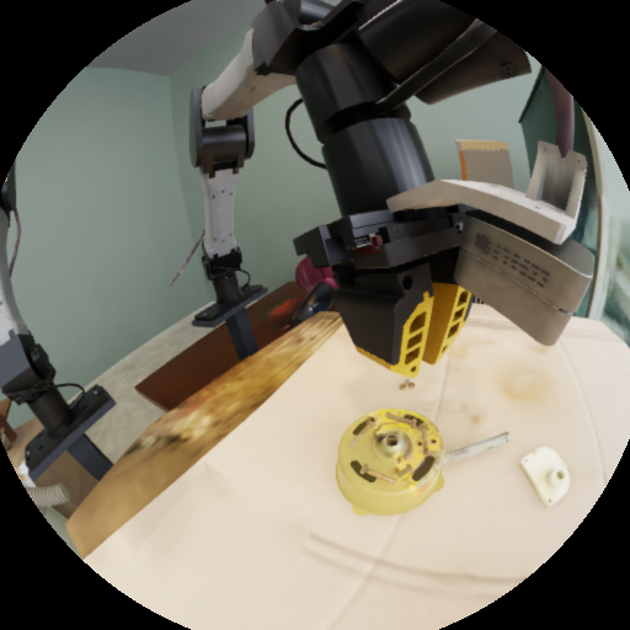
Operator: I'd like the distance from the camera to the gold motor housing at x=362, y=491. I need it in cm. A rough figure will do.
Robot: 11 cm
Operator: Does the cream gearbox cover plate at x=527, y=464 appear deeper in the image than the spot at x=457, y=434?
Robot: no
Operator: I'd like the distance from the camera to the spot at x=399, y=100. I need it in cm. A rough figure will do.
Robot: 6 cm
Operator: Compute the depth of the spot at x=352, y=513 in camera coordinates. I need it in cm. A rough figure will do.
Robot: 12 cm
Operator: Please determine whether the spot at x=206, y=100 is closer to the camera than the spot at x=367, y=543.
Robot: no
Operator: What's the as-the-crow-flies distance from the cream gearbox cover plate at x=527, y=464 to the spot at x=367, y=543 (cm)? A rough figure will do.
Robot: 13 cm
